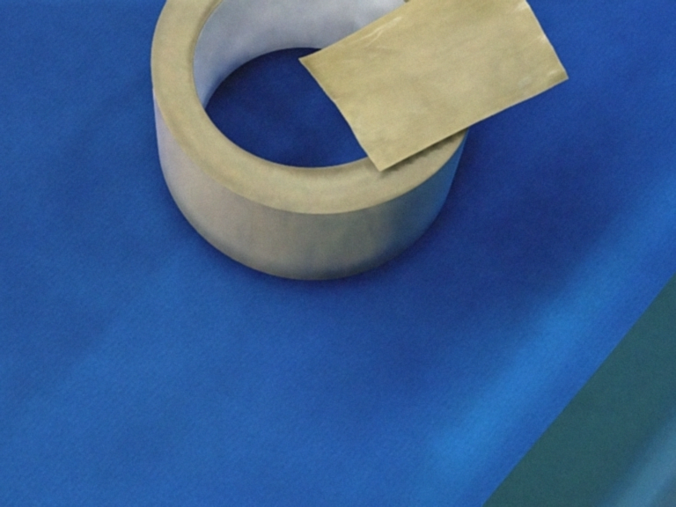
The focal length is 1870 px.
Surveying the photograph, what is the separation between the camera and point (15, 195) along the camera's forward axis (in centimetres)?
64.5

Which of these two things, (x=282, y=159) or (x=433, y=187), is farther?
(x=282, y=159)

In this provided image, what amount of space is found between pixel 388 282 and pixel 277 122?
72 mm

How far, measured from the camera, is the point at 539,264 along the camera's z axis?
647 mm

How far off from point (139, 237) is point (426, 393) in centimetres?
11.2

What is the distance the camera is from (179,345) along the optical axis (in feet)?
2.055

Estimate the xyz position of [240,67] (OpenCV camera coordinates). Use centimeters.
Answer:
(-3.5, -6.7, 67.1)

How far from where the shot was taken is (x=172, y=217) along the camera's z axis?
0.645m

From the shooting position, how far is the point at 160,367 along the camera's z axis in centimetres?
62.3

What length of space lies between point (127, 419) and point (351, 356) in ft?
0.255

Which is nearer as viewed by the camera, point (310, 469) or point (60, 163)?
point (310, 469)

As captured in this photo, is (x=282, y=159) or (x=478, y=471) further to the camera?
(x=282, y=159)

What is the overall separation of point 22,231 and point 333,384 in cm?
11.9

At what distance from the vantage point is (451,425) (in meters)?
0.621

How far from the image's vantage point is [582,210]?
65.6cm

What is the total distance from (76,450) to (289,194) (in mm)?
110

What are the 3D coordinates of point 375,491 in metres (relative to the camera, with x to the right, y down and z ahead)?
(0.012, 0.078, 0.610)

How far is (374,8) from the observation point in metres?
0.640

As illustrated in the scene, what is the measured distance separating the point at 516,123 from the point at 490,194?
0.099 feet

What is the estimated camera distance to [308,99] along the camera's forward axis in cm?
66.8

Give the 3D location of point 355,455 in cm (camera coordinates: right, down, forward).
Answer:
(0.6, 6.6, 61.5)
